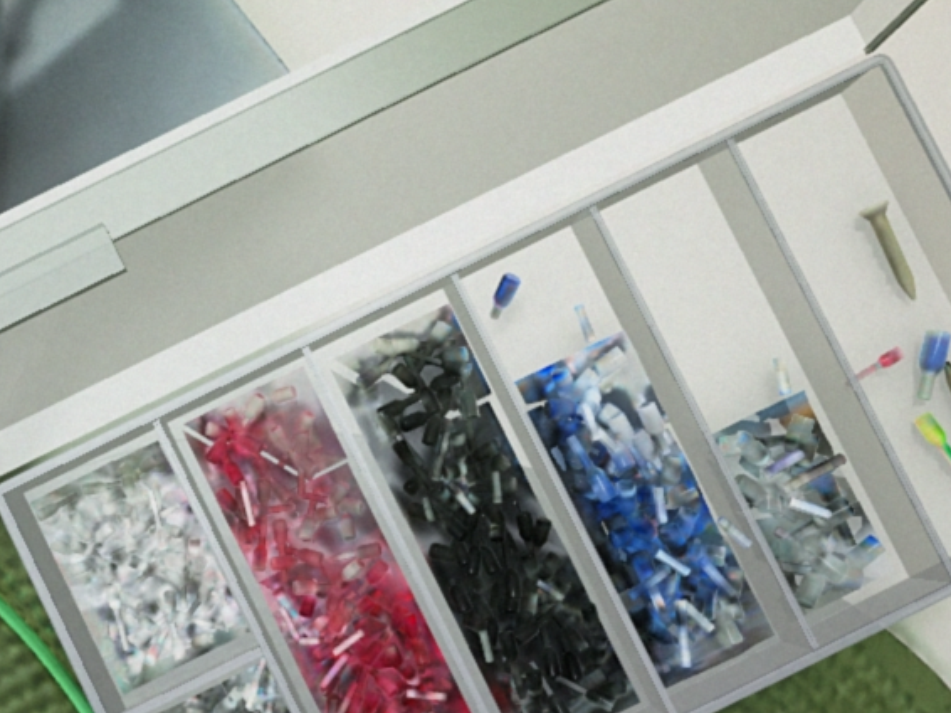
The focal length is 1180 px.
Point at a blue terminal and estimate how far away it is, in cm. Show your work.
Pixel: (938, 359)
Edge pixels: (923, 399), (938, 330)
Size in pixels = √((938 - 923)² + (399 - 330)²) = 71 px
Real size ≈ 1.6 cm
Depth = focal length × real size / size in pixels = 1180 × 1.6 / 71 = 26.6 cm
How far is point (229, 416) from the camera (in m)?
0.261
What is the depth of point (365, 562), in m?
0.263
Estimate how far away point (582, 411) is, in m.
0.259
